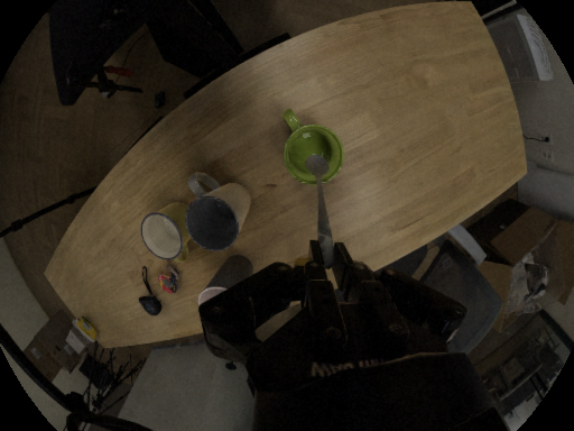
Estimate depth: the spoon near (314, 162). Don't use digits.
twenty-six centimetres

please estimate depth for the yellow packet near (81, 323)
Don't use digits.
sixty centimetres

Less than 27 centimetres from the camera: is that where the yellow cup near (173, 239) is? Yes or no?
no

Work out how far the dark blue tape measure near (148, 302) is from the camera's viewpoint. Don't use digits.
forty-nine centimetres

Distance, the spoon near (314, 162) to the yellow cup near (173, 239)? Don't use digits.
thirty-four centimetres

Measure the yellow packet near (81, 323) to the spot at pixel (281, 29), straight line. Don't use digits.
one hundred seventy-three centimetres

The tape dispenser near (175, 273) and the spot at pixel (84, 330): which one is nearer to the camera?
the tape dispenser near (175, 273)

